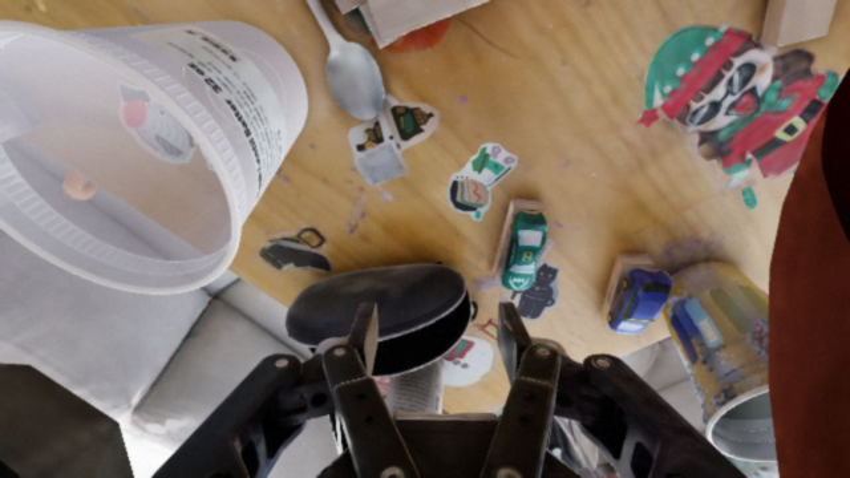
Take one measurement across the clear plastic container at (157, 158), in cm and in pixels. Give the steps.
True size ≈ 12.0 cm
Edge pixels: (154, 25), (154, 294)
Apparent size = 294 − 25 = 269 px
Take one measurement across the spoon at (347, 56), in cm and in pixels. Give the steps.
True size ≈ 2.9 cm
Edge pixels: (326, 62), (369, 52)
Apparent size = √((369 − 326)² + (62 − 52)²) = 44 px
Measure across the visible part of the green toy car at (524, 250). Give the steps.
True size ≈ 2.6 cm
Edge pixels: (506, 247), (541, 254)
Apparent size = √((541 − 506)² + (254 − 247)²) = 36 px
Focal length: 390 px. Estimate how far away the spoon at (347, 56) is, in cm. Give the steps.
Distance = focal length × true size / apparent size = 390 × 2.9 / 44 = 25.7 cm
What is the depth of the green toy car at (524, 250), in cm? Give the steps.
Distance = focal length × true size / apparent size = 390 × 2.6 / 36 = 28.2 cm
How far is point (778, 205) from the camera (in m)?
0.29
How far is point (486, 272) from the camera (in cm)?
34.7
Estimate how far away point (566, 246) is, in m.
0.32
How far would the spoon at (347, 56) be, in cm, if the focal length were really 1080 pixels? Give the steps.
Distance = focal length × true size / apparent size = 1080 × 2.9 / 44 = 71.2 cm
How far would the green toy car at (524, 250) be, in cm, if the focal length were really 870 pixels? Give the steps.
Distance = focal length × true size / apparent size = 870 × 2.6 / 36 = 62.8 cm
